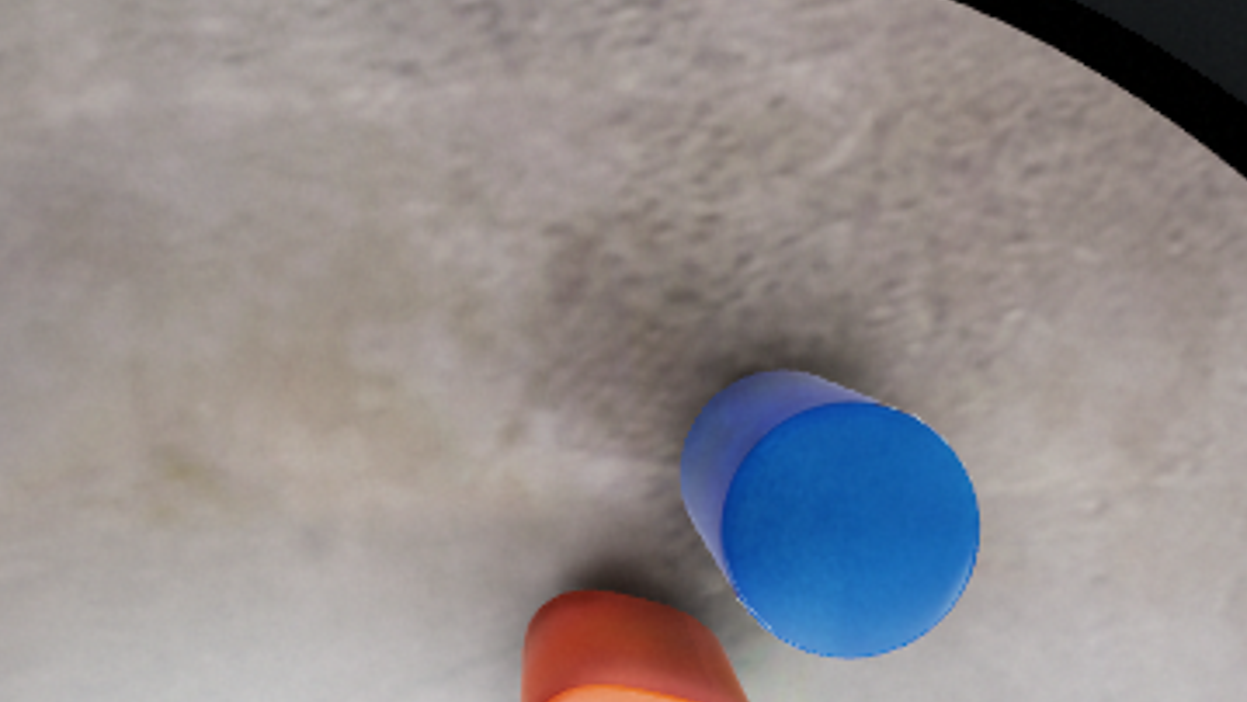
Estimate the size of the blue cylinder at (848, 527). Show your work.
Physical size ≈ 4.5 cm
Endpoints: (757, 375), (915, 639)
Size in pixels = √((915 - 757)² + (639 - 375)²) = 308 px
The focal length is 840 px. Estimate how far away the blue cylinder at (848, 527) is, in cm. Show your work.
Depth = focal length · physical size / size in pixels = 840 · 4.5 / 308 = 12.3 cm
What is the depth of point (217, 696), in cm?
15.1
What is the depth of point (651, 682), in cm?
12.0
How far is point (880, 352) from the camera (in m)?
0.151
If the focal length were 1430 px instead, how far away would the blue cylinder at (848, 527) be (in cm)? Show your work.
Depth = focal length · physical size / size in pixels = 1430 · 4.5 / 308 = 20.9 cm
